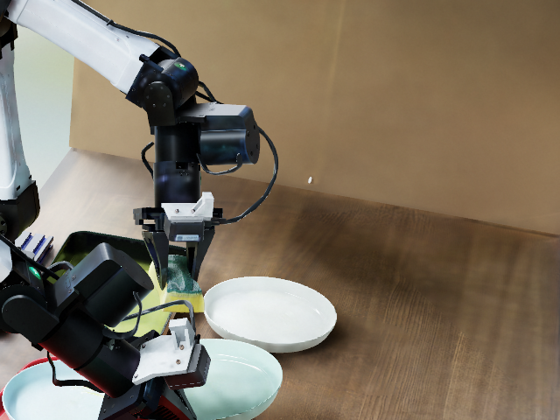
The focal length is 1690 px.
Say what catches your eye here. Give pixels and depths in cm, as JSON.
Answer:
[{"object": "white plate", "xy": [246, 319], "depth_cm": 230.2}]

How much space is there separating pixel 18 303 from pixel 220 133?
0.434m

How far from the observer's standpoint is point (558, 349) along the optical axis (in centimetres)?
233.7

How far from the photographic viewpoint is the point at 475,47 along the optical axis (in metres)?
2.583

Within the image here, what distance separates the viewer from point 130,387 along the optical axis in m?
1.776

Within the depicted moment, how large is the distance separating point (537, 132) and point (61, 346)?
110.9 centimetres

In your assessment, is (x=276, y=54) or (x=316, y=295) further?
(x=276, y=54)

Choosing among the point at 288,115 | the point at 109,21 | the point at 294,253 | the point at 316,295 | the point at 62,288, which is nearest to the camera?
the point at 62,288

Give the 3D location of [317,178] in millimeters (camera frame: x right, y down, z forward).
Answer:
(60, -50, 2708)

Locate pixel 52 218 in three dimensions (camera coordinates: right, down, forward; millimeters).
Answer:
(-340, 12, 2520)

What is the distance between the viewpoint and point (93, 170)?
2689 mm

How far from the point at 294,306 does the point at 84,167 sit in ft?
1.703

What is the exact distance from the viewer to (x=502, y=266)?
2.549m

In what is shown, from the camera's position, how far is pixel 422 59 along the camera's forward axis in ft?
8.549

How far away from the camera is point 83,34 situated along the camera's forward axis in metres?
2.034

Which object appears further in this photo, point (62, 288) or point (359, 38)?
point (359, 38)

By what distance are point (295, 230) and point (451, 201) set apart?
0.275m

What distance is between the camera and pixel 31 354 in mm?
2164
